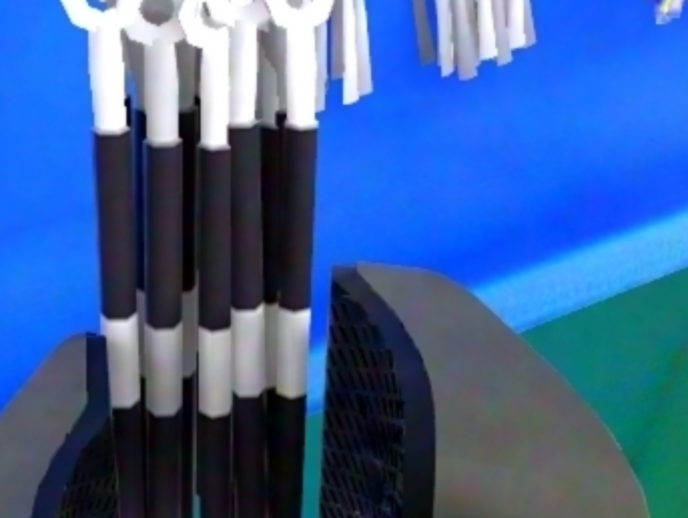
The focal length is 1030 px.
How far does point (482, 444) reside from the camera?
88 mm

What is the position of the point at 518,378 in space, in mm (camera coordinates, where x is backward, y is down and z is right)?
(-92, 10, 14)

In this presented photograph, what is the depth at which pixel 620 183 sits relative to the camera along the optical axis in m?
0.22

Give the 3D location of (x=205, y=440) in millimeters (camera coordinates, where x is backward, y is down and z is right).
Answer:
(-130, 23, -17)

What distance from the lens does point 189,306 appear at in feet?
0.41

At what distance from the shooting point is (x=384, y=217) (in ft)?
0.70

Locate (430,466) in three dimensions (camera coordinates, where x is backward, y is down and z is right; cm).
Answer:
(-8.8, 1.7, 0.7)

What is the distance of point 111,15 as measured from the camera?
104 millimetres

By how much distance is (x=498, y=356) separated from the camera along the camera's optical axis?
0.09 metres

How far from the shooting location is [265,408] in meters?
0.13

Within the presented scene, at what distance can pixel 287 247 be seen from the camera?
12.1 cm

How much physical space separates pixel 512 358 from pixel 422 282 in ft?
0.04

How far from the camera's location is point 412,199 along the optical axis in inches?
8.66
